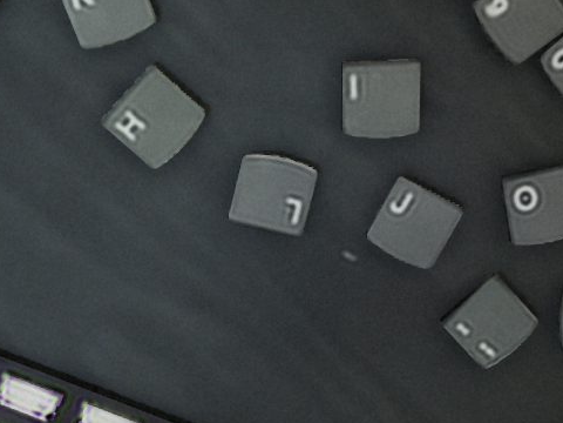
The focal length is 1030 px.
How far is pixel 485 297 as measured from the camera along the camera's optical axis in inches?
8.37

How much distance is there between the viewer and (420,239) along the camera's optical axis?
209 millimetres

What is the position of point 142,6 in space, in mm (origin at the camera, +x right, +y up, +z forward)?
(-26, 39, 194)

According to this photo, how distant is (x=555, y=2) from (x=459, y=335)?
2.73 inches

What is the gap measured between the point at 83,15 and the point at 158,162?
0.03 m

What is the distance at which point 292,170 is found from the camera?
8.00 inches

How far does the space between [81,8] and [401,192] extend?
0.07 m

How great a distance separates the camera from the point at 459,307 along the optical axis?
0.21 meters

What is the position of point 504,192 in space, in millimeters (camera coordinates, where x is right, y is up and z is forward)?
(45, 4, 208)

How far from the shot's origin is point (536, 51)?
0.20 metres

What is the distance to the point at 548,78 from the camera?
0.669ft

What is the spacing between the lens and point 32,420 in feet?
0.69

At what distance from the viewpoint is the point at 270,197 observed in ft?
0.67

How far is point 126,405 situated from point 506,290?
81 mm
